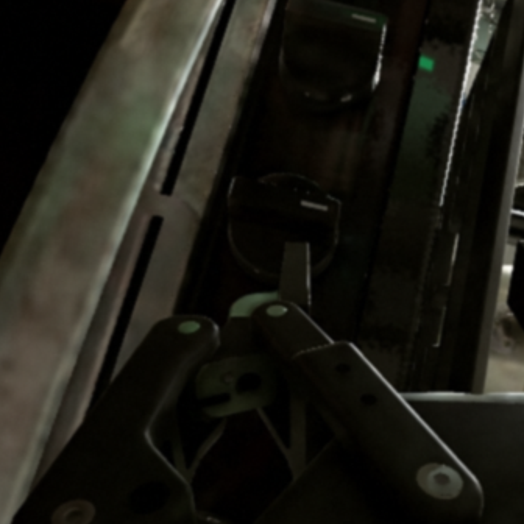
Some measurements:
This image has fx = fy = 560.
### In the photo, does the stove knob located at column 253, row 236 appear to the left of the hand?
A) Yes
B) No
A) Yes

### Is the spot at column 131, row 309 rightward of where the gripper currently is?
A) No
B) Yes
A) No

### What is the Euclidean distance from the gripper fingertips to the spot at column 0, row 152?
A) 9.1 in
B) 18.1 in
A) 9.1 in

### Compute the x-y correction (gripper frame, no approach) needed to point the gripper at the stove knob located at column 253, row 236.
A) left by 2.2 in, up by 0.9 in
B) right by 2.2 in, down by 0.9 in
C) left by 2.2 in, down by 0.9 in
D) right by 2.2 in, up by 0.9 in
C) left by 2.2 in, down by 0.9 in

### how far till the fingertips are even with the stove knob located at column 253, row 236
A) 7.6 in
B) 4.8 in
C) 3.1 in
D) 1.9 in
C) 3.1 in

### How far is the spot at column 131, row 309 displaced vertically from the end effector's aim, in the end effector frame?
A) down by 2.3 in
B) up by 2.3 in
A) down by 2.3 in

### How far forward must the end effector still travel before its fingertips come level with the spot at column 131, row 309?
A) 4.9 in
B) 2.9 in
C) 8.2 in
B) 2.9 in

